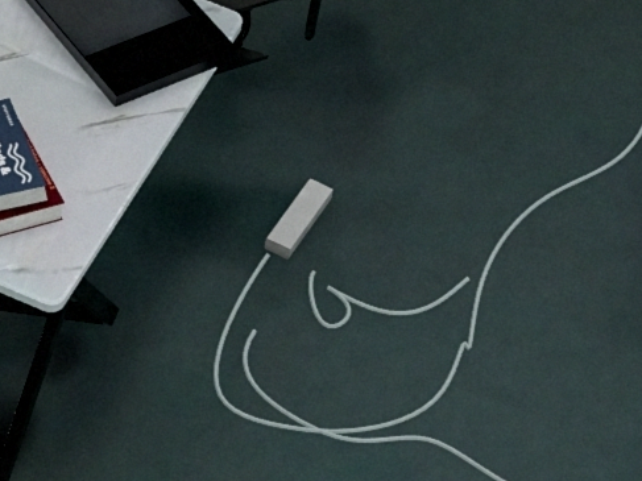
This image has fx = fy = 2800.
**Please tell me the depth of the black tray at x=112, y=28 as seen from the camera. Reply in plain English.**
Seen from the camera, the black tray at x=112, y=28 lies at a depth of 4.42 meters.

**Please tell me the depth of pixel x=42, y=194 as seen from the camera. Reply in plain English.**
Seen from the camera, pixel x=42, y=194 lies at a depth of 4.10 meters.

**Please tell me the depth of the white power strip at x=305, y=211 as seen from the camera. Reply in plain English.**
Seen from the camera, the white power strip at x=305, y=211 lies at a depth of 5.19 meters.

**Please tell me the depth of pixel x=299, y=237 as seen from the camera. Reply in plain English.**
Seen from the camera, pixel x=299, y=237 lies at a depth of 5.16 meters.

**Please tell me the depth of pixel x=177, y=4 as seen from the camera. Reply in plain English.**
Seen from the camera, pixel x=177, y=4 lies at a depth of 4.48 meters.

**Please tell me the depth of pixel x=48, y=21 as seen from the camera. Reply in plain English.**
Seen from the camera, pixel x=48, y=21 lies at a depth of 4.41 meters.

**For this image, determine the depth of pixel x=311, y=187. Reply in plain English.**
The depth of pixel x=311, y=187 is 5.23 meters.

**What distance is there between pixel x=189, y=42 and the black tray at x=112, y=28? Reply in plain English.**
The real-world distance between pixel x=189, y=42 and the black tray at x=112, y=28 is approximately 0.12 meters.

